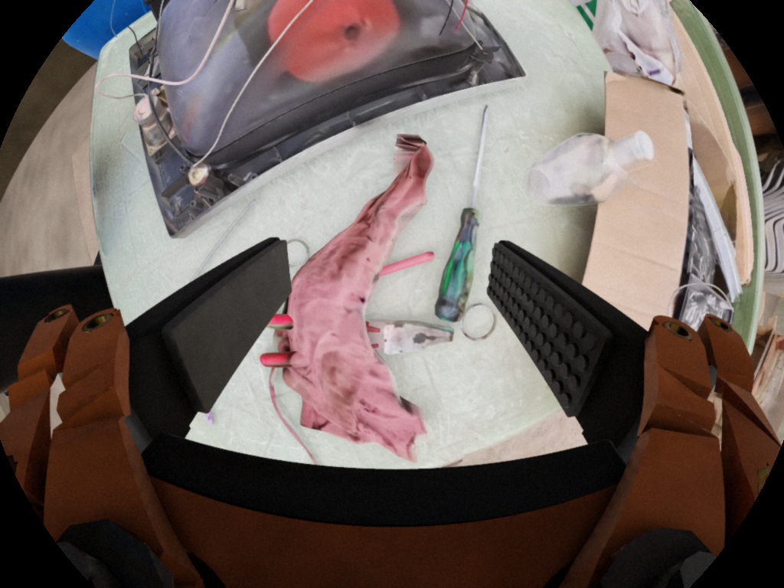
Report the horizontal and vertical correction that brings the gripper in line with the translucent plastic bottle at (567, 175). A rough figure will do. Reply in plain English. 16 cm to the right and 4 cm up, then it's aligned.
What's the approach distance from the fingertips to the green handled screwdriver at (458, 291)? A rough figure will do. Tell me briefly. 15 cm more.
Are you pointing at the green handled screwdriver at (458, 291) closely enough that the miss is under 4.2 cm? no
Relative to the gripper's current aim, how far over and up or down is the red handled pliers at (380, 338)? A rough figure will do. Reply in plain English. 1 cm to the left and 13 cm down in the end effector's frame.
